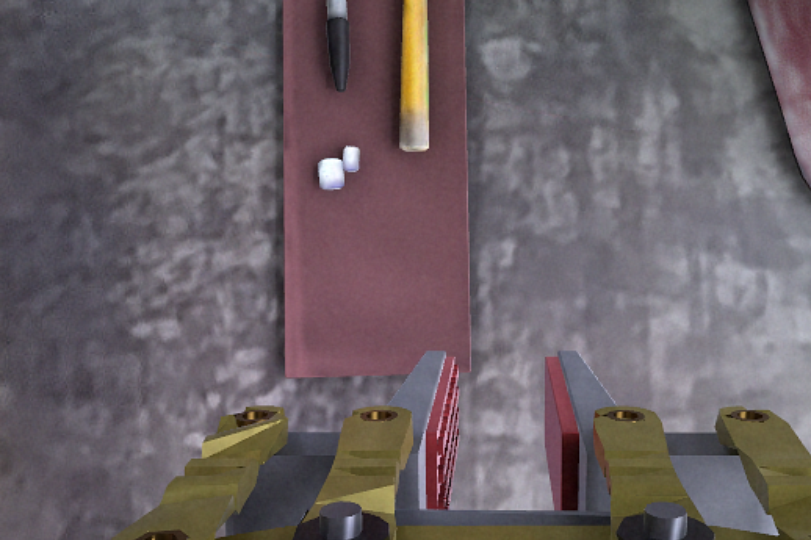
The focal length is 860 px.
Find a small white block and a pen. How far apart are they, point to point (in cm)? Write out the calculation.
Small white block: pixel (326, 176), depth ≈ 31.4 cm
Pen: pixel (337, 61), depth ≈ 31.4 cm
Offset across the image ≈ 4.2 cm
Depth offset = 31.4 − 31.4 = 0.0 cm
Total distance = √(offset across the image² + depth offset²) = √(4.2² + 0.0²) = 4.2 cm
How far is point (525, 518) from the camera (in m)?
0.11
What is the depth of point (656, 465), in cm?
11.5
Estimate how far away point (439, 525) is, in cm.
11.0
